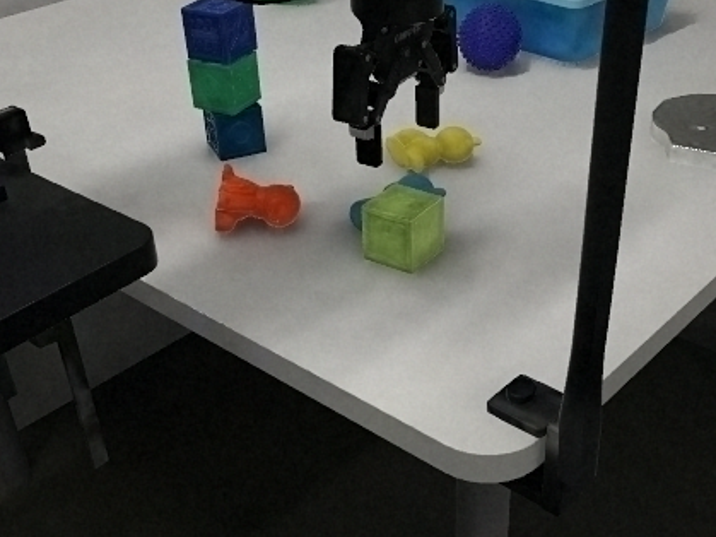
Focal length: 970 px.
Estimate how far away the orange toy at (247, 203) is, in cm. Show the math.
True size: about 7.8 cm
Edges: (217, 196), (297, 215)
Size in the image = sqrt((297 - 217)^2 + (215 - 196)^2) = 82 px
Depth = focal length * true size / size in the image = 970 * 7.8 / 82 = 92.3 cm
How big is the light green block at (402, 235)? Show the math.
True size: about 8.3 cm
Edges: (402, 185), (402, 271)
Size in the image = 271 - 185 = 86 px
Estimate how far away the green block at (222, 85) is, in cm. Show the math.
True size: about 7.4 cm
Edges: (191, 89), (259, 81)
Size in the image = sqrt((259 - 191)^2 + (89 - 81)^2) = 68 px
Depth = focal length * true size / size in the image = 970 * 7.4 / 68 = 105.6 cm
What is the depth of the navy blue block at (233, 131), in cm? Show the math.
True size: about 6.7 cm
Edges: (206, 136), (264, 127)
Size in the image = sqrt((264 - 206)^2 + (136 - 127)^2) = 59 px
Depth = focal length * true size / size in the image = 970 * 6.7 / 59 = 110.2 cm
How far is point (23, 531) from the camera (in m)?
1.638
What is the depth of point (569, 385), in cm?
65.2
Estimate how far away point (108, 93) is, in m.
1.255
